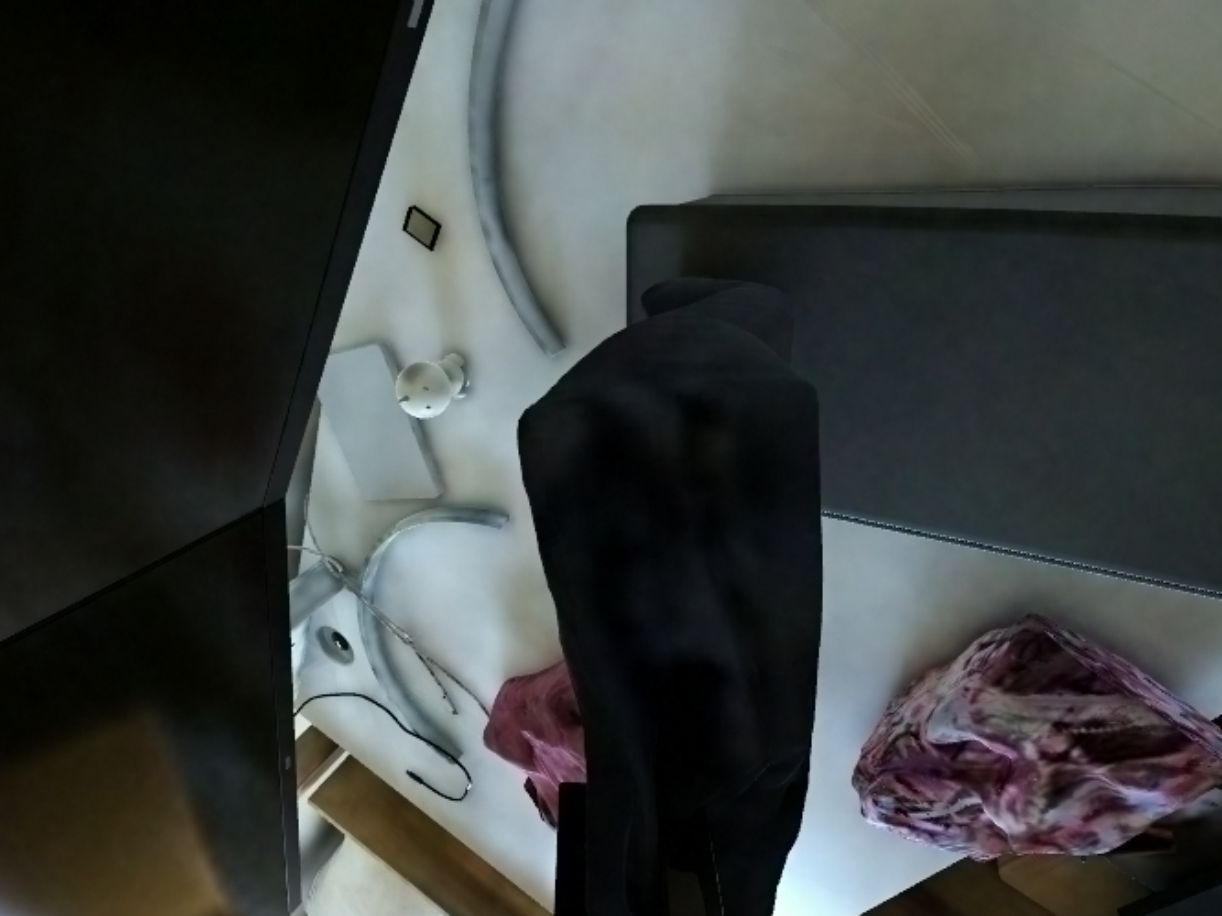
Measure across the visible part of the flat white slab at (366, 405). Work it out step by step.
Real size ≈ 15.7 cm
Edges: (345, 350), (402, 498)
Size in pixels = √((402 - 345)² + (498 - 350)²) = 159 px
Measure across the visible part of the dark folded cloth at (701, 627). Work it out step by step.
Real size ≈ 3.5 cm
Edges: (562, 648), (822, 610)
Size in pixels = √((822 - 562)² + (648 - 610)²) = 263 px
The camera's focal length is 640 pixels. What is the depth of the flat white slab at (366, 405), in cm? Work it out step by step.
Depth = focal length · real size / size in pixels = 640 · 15.7 / 159 = 63.2 cm
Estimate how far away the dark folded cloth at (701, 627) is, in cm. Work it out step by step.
Depth = focal length · real size / size in pixels = 640 · 3.5 / 263 = 8.5 cm
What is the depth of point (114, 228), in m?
0.205
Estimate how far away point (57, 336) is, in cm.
21.5
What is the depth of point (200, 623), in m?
0.410
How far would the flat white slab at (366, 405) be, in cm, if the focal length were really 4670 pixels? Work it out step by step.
Depth = focal length · real size / size in pixels = 4670 · 15.7 / 159 = 461.1 cm
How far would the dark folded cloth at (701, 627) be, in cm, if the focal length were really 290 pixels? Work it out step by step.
Depth = focal length · real size / size in pixels = 290 · 3.5 / 263 = 3.9 cm
